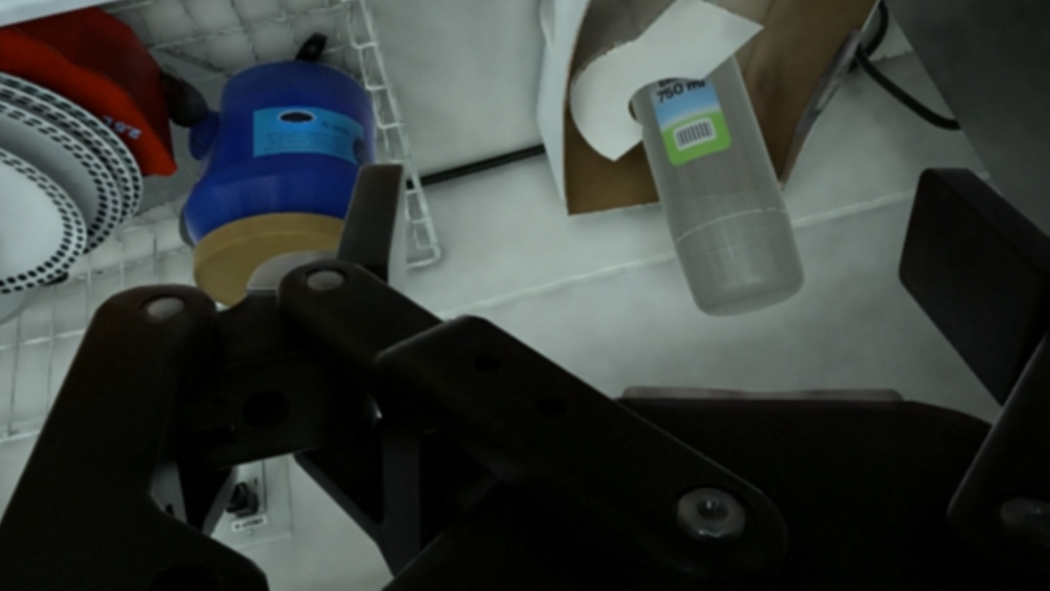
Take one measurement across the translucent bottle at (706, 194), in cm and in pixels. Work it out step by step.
True span: about 8.9 cm
Opposite edges: (662, 210), (774, 172)
Span in pixels = sqrt((774 - 662)^2 + (210 - 172)^2) = 118 px
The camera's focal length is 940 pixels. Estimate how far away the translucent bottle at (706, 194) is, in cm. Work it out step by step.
Distance = focal length * true span / span in pixels = 940 * 8.9 / 118 = 70.9 cm
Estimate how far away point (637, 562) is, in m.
0.074
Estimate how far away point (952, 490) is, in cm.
8.7
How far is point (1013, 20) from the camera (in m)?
0.602
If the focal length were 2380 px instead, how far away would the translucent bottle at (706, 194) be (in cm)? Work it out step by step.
Distance = focal length * true span / span in pixels = 2380 * 8.9 / 118 = 179.5 cm
